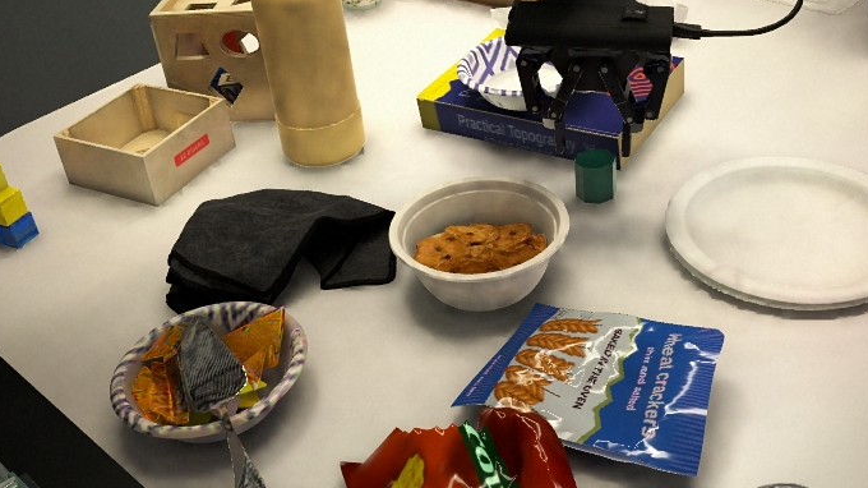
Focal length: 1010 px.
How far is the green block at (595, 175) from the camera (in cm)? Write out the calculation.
Real span ≈ 5.2 cm
Edge pixels: (595, 149), (595, 203)
Span in the image = 203 - 149 = 54 px
Distance from the camera = focal length · real span / span in the image = 1010 · 5.2 / 54 = 97.3 cm
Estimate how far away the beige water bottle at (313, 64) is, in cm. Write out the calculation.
Real span ≈ 8.9 cm
Edge pixels: (267, 74), (350, 58)
Span in the image = √((350 - 267)² + (74 - 58)²) = 85 px
Distance from the camera = focal length · real span / span in the image = 1010 · 8.9 / 85 = 105.8 cm
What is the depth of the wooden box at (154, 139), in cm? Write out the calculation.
Real span ≈ 17.9 cm
Edge pixels: (80, 186), (221, 98)
Span in the image = √((221 - 80)² + (186 - 98)²) = 166 px
Distance from the camera = focal length · real span / span in the image = 1010 · 17.9 / 166 = 108.9 cm
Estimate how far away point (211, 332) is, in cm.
80.6
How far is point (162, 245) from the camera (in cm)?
99.1
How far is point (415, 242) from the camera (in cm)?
89.7
